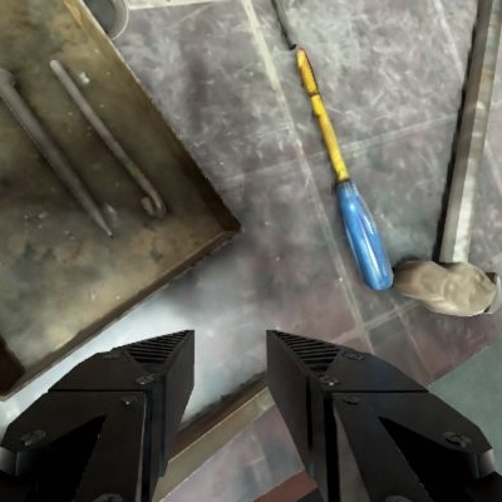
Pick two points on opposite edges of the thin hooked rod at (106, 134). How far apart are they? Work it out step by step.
Physical size ≈ 12.5 cm
Edges: (57, 60), (161, 216)
Apparent size = √((161 - 57)² + (216 - 60)²) = 187 px
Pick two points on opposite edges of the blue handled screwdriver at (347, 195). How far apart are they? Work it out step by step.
Physical size ≈ 20.9 cm
Edges: (296, 52), (381, 288)
Apparent size = √((381 - 296)² + (288 - 52)²) = 251 px
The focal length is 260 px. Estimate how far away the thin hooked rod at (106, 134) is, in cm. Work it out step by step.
Depth = focal length · physical size / apparent size = 260 · 12.5 / 187 = 17.4 cm
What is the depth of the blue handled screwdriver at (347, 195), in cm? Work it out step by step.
Depth = focal length · physical size / apparent size = 260 · 20.9 / 251 = 21.6 cm
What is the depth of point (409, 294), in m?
0.225
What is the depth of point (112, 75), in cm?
18.9
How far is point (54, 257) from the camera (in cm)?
17.1
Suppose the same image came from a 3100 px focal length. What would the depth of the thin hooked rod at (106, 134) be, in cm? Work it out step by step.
Depth = focal length · physical size / apparent size = 3100 · 12.5 / 187 = 207.2 cm
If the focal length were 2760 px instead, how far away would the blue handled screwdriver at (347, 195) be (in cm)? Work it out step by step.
Depth = focal length · physical size / apparent size = 2760 · 20.9 / 251 = 229.8 cm
